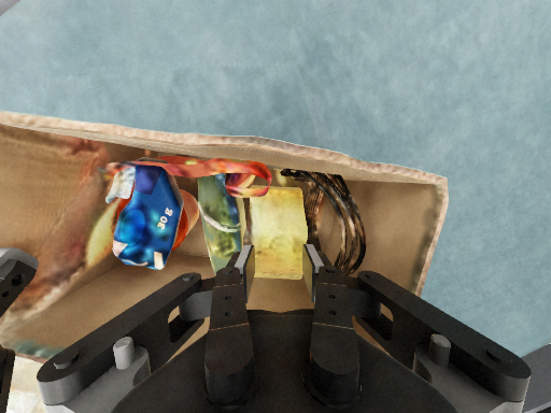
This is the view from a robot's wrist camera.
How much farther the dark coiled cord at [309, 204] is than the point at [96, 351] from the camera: 18.9 centimeters.
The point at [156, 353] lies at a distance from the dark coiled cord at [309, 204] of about 19.9 centimeters.
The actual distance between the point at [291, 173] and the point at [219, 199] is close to 6.8 centimeters.
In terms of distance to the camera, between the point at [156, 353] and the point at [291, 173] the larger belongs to the point at [291, 173].
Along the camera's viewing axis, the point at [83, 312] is 15.3 centimeters out.
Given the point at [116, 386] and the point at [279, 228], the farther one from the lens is the point at [279, 228].
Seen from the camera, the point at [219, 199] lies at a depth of 18.9 centimeters.
